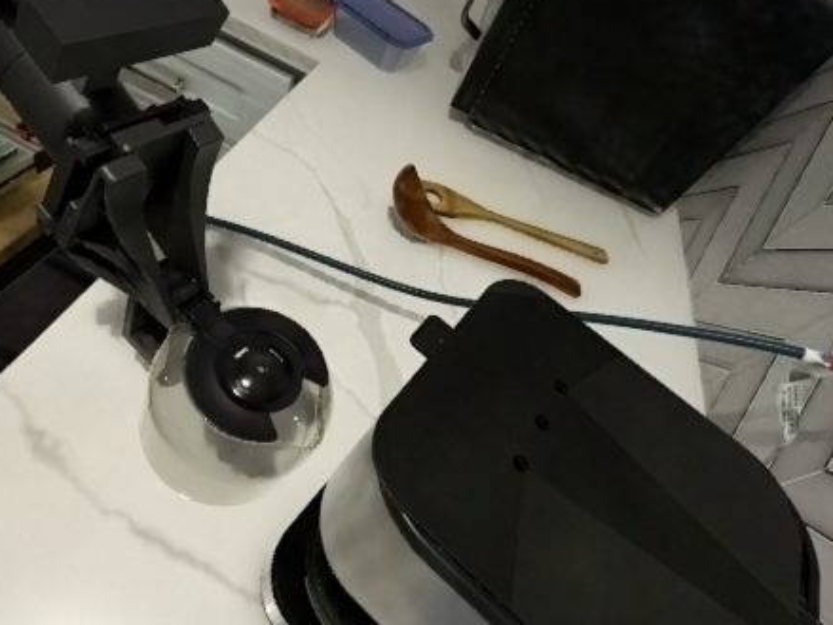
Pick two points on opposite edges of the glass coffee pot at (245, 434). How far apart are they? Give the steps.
Actual size ≈ 12.6 cm
Edge pixels: (167, 485), (255, 308)
Apparent size = √((255 − 167)² + (485 − 308)²) = 198 px
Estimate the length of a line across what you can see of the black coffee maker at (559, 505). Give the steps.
Actual size ≈ 20.3 cm
Edge pixels: (307, 505), (793, 505)
Apparent size = 793 − 307 = 486 px
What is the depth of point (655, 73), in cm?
68.0
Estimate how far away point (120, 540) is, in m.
0.351
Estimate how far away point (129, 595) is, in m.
0.334
